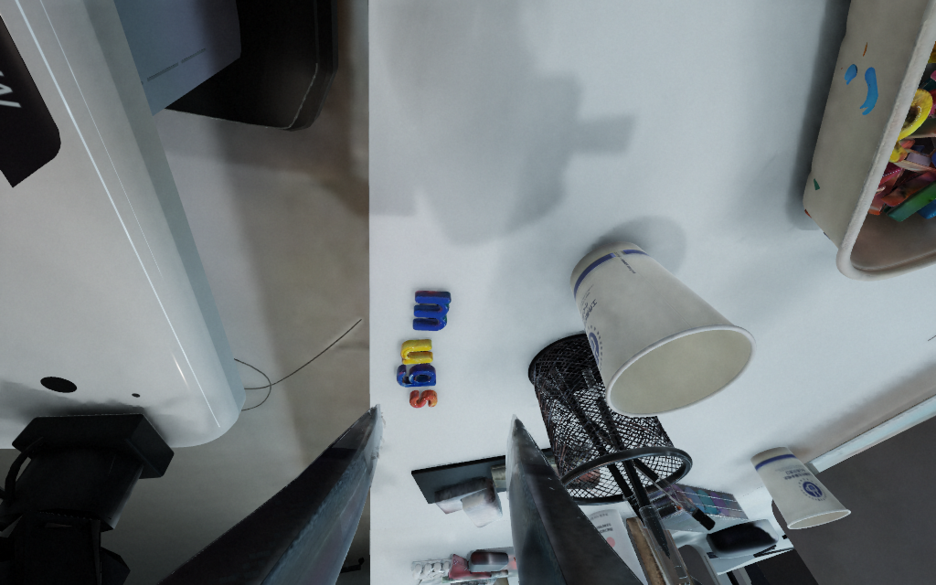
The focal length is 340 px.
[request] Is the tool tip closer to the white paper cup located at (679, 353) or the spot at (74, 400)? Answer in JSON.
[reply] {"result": "white paper cup located at (679, 353)"}
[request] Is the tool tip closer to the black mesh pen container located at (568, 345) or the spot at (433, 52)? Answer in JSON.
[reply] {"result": "spot at (433, 52)"}
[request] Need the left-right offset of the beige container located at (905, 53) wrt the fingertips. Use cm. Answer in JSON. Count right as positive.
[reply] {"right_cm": 16.4}
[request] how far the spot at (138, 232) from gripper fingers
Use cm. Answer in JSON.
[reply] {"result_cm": 20.3}
